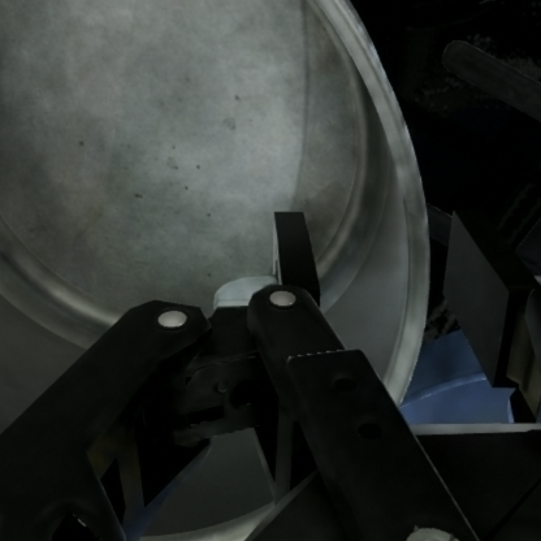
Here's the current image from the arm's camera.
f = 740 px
> What is the true 3D distance from point [91, 42] to point [406, 174], in cm?
14.2 cm
> Judging from the image, how far is point [241, 92] from point [333, 184], in cm?
4.2 cm
> Range to point [333, 184], in cm?
24.3 cm
> If you stretched a string from point [316, 181] straight to point [99, 202], how long would it be, in cm?
8.0 cm
